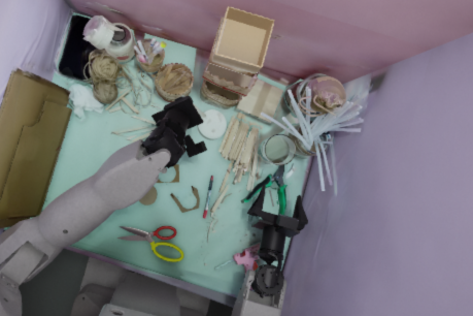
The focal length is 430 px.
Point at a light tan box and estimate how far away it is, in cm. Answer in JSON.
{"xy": [244, 31], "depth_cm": 90.9}
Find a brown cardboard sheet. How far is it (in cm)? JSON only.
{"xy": [39, 151], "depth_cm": 110.7}
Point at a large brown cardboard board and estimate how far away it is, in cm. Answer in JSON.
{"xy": [41, 88], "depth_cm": 105.5}
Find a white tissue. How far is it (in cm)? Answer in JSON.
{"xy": [79, 103], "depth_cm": 119.8}
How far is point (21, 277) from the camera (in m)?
0.936
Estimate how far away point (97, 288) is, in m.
1.619
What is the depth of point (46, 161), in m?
1.149
